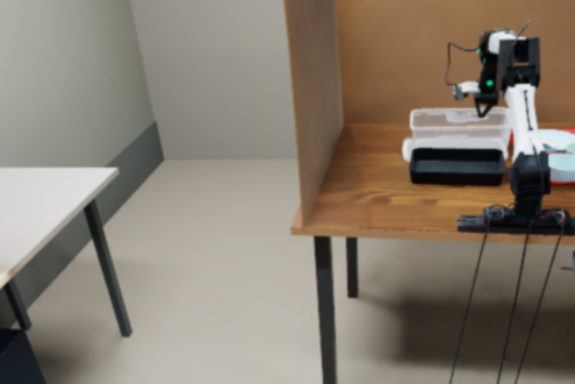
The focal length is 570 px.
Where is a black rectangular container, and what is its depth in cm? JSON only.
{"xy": [424, 163], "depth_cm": 180.9}
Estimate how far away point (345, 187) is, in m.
1.72
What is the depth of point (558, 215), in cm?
136.5
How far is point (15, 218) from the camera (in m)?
1.80
